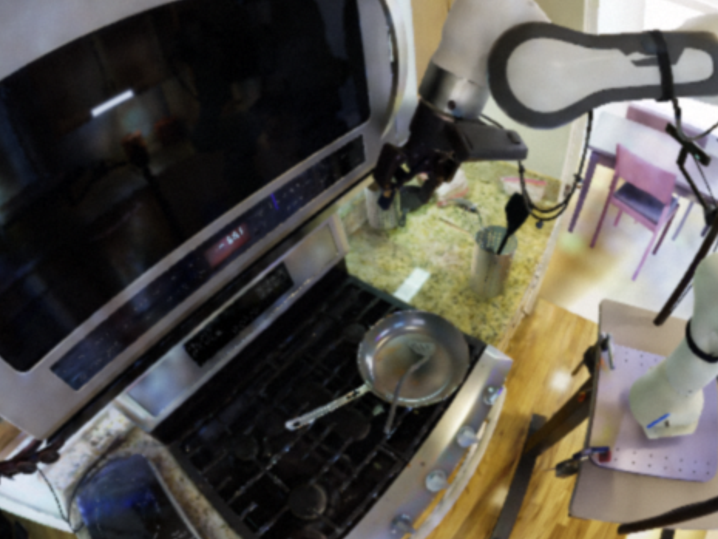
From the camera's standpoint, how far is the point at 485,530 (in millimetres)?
1199

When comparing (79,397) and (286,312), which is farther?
(286,312)

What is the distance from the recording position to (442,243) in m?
1.182

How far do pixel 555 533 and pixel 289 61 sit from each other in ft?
6.257

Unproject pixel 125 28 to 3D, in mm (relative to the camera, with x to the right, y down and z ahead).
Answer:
(-187, -188, 187)

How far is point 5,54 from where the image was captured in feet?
0.391

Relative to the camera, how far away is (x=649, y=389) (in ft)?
1.784

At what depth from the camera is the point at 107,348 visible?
0.964 ft

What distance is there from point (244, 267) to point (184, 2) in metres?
0.308

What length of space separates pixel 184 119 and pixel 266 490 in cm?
79.2

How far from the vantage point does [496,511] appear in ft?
4.104

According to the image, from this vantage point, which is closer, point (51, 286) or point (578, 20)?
point (51, 286)

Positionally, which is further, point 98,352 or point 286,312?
point 286,312

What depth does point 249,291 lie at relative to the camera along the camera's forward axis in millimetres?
788

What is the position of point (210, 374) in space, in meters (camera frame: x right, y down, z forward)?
(-0.350, 0.258, 0.764)

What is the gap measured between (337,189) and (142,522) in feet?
2.775

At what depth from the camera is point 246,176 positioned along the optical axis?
1.179 ft
